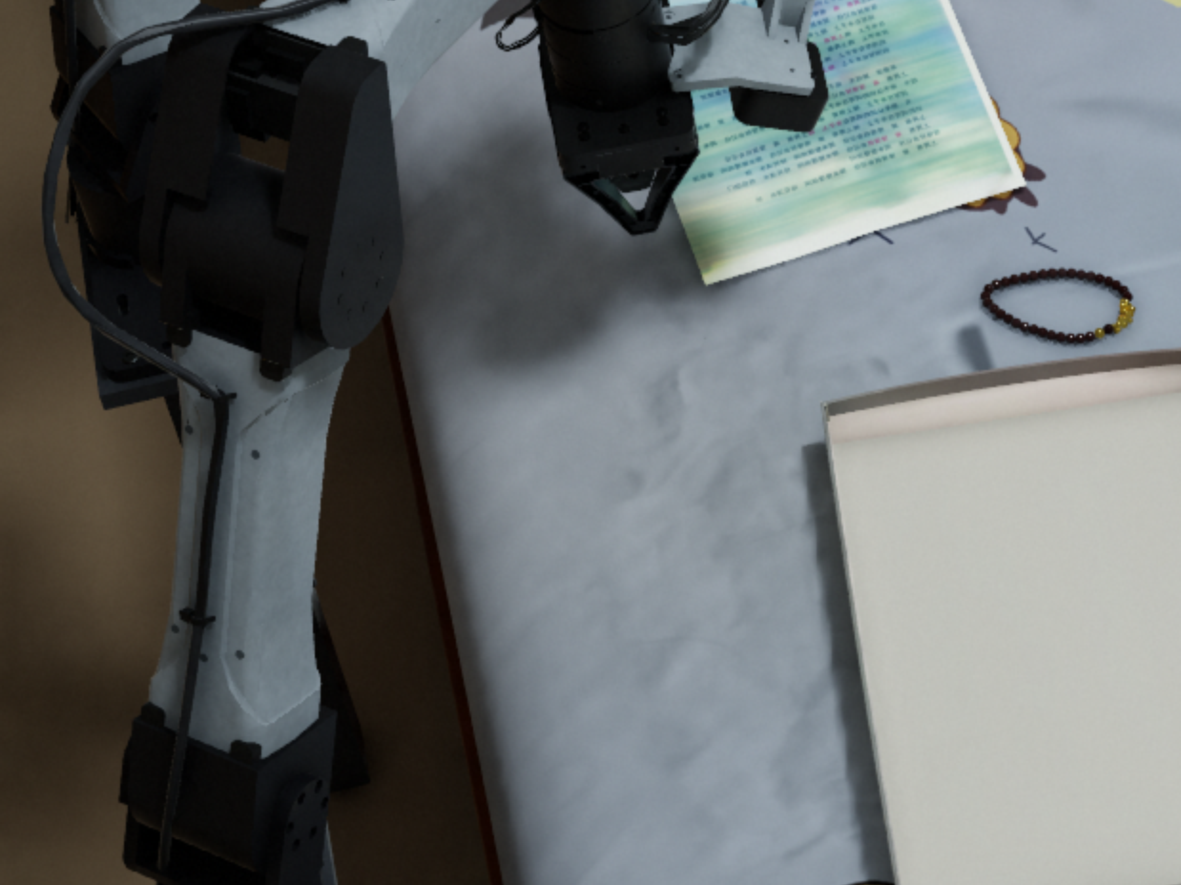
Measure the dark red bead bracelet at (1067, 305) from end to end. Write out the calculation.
Real size ~ 7.5 cm
Opposite edges: (983, 305), (1131, 305)
Size in pixels = 1131 - 983 = 148 px
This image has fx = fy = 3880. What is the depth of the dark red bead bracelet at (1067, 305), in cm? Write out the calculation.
Depth = focal length * real size / size in pixels = 3880 * 7.5 / 148 = 196.6 cm
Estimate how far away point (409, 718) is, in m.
2.506
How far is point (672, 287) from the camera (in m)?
2.016
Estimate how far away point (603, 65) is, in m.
1.816
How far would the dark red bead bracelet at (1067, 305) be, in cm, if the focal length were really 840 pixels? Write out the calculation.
Depth = focal length * real size / size in pixels = 840 * 7.5 / 148 = 42.6 cm
